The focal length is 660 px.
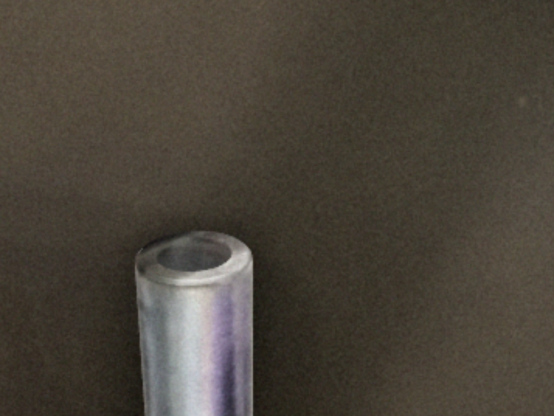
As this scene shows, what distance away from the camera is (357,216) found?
0.186 meters

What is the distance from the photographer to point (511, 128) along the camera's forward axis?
17.8 centimetres

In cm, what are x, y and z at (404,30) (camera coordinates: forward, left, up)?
(16.7, -3.2, 4.5)

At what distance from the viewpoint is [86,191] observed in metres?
0.178

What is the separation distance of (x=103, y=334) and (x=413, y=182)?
100 mm

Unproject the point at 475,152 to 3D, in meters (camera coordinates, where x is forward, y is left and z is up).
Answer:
(0.180, -0.053, 0.015)

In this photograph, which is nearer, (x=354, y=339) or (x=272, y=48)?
(x=272, y=48)

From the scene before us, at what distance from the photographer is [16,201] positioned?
0.178 m

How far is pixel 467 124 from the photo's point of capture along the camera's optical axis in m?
0.177

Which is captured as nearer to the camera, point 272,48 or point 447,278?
point 272,48

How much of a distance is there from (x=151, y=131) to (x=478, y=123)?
0.087m

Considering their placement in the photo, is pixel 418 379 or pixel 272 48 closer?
pixel 272 48

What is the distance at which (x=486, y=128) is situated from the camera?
0.178m

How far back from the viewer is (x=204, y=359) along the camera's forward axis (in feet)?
0.541

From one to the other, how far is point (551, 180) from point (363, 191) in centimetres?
5.1

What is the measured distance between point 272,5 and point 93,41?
0.046 m

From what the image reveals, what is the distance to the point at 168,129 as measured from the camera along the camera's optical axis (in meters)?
0.173

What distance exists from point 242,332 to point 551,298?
0.093 metres

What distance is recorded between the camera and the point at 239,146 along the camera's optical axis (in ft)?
0.577

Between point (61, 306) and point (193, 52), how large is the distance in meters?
0.084

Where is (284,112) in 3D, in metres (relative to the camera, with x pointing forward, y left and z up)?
(0.173, -0.002, 0.025)
